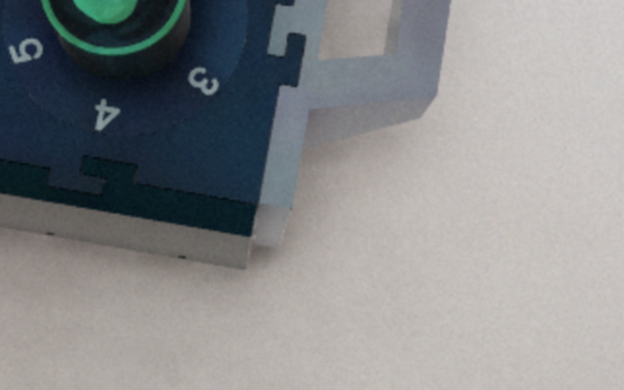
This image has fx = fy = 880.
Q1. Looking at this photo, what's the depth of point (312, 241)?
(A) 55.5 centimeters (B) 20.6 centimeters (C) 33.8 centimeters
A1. C

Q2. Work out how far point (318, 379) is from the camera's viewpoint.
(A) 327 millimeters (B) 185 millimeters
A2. A

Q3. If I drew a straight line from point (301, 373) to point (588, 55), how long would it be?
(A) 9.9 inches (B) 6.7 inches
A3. B

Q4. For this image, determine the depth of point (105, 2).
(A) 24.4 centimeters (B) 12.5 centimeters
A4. A

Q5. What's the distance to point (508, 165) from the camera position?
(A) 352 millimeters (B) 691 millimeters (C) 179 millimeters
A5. A

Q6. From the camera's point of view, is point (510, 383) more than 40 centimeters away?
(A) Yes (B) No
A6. B

